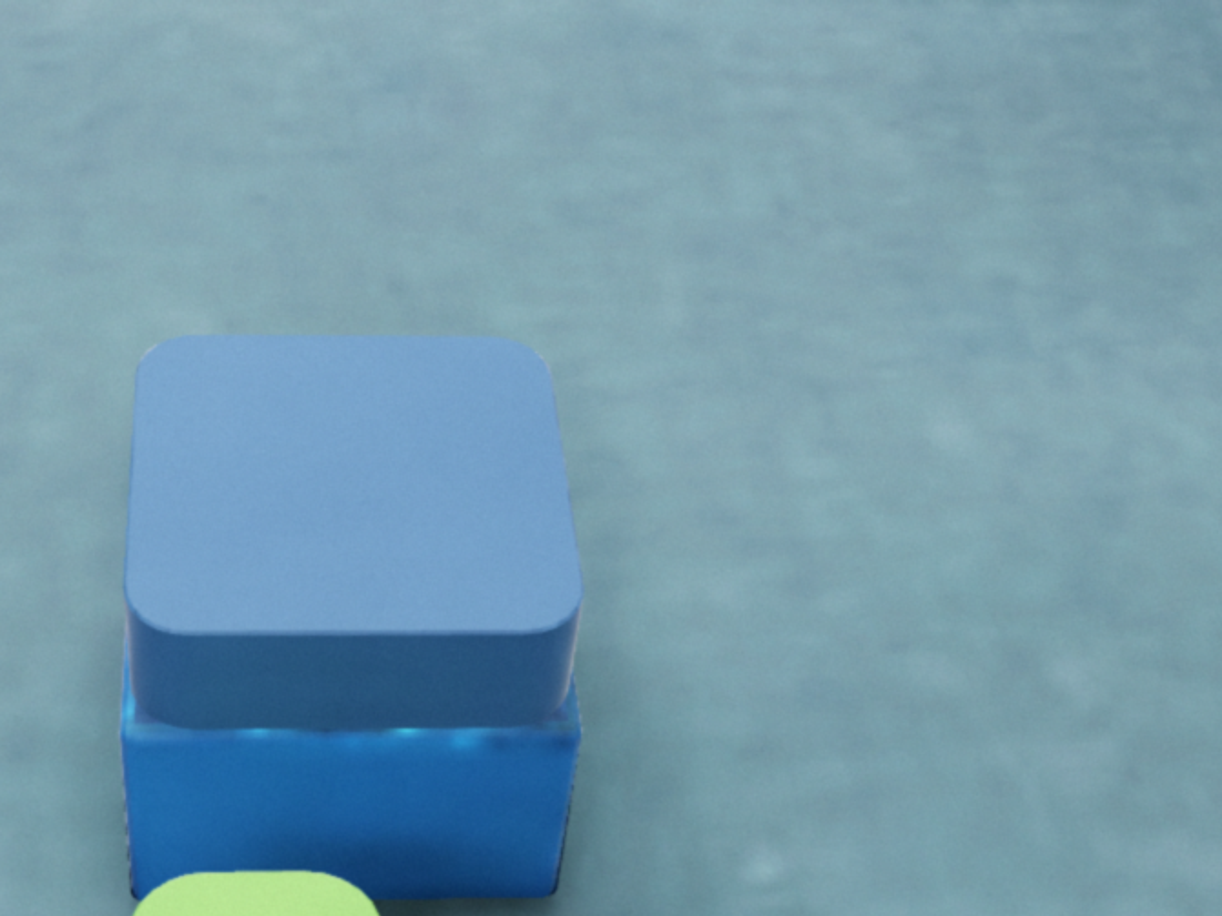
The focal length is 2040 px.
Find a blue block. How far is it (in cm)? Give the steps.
Position in the image: (270, 479)
Edge pixels: (125, 618), (580, 618)
Span in pixels = 580 - 125 = 455 px
Physical span ≈ 5.9 cm
Depth = focal length × physical span / span in pixels = 2040 × 5.9 / 455 = 26.5 cm
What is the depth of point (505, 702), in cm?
27.2
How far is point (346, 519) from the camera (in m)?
0.274
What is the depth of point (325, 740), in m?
0.274
